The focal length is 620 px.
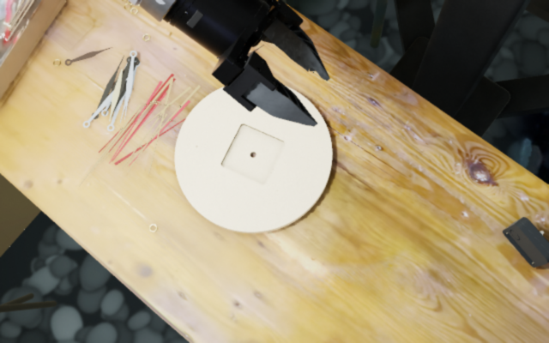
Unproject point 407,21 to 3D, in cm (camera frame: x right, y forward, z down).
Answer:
(34.7, 161.7, -39.4)

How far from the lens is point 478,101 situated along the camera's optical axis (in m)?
1.52

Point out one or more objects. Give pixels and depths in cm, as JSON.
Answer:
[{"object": "black clock movement", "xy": [531, 238], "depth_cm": 71.2}, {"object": "cardboard box", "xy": [8, 66], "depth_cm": 84.4}]

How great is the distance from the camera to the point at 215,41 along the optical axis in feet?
1.79

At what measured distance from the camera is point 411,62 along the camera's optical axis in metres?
1.56

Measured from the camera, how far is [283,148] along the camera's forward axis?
808 mm

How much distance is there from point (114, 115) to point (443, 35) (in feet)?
2.13

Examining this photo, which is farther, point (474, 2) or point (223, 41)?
point (474, 2)

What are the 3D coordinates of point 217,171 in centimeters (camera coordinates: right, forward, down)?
(-7.4, 80.6, 0.1)

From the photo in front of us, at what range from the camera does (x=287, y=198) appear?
31.12 inches

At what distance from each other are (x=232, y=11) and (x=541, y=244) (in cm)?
44.5

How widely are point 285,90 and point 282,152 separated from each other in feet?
0.88

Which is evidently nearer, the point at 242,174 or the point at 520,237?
the point at 520,237

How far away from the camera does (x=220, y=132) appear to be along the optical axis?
819mm

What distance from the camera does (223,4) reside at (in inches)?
20.91

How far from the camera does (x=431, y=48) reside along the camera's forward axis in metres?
1.23

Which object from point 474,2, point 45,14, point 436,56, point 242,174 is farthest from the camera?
point 436,56

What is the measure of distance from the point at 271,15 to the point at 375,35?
1146 millimetres
